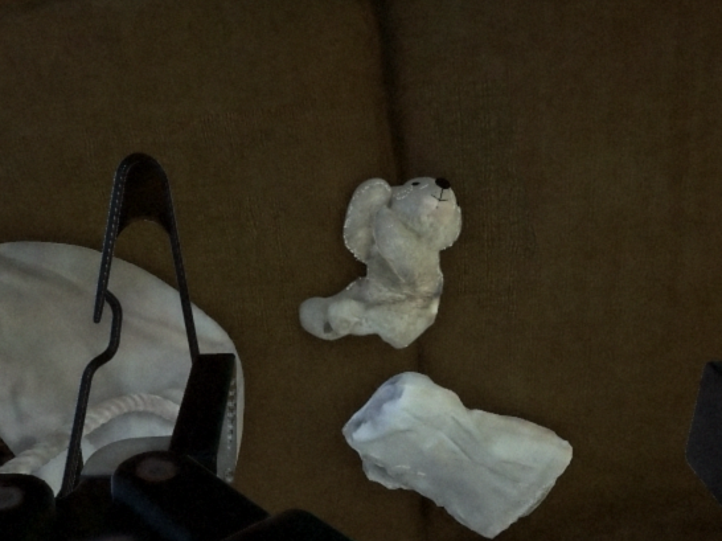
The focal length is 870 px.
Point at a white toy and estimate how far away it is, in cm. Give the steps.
Location: (421, 214)
Opposite edges: (360, 335), (405, 182)
Size in pixels = √((405 - 360)² + (335 - 182)²) = 159 px
True size ≈ 14.5 cm
Distance from the camera = focal length · true size / size in pixels = 870 · 14.5 / 159 = 79.3 cm
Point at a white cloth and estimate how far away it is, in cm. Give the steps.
Location: (503, 476)
Opposite edges: (363, 407), (546, 497)
Size in pixels = √((546 - 363)² + (497 - 407)²) = 204 px
True size ≈ 19.8 cm
Distance from the camera = focal length · true size / size in pixels = 870 · 19.8 / 204 = 84.4 cm
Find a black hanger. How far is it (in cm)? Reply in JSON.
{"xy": [150, 201], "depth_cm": 56.8}
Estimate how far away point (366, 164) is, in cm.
80.1
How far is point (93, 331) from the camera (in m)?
0.71
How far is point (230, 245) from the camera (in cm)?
83.3
